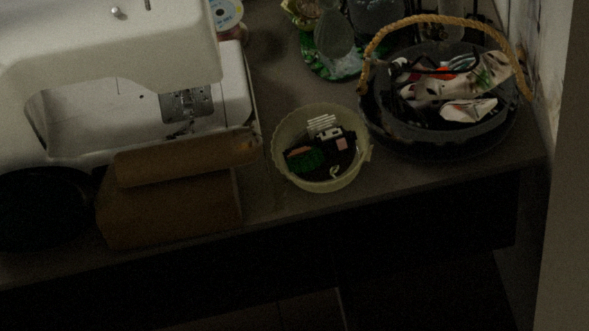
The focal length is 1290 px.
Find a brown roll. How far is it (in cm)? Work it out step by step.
Pixel: (211, 158)
Edges: (114, 163), (264, 148)
Apparent size = sqrt((264 - 114)**2 + (163 - 148)**2) = 151 px
Physical size ~ 18.7 cm
Depth = focal length * physical size / apparent size = 1290 * 18.7 / 151 = 159.8 cm
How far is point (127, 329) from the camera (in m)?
1.974
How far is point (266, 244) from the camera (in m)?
1.817
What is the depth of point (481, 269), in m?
2.398
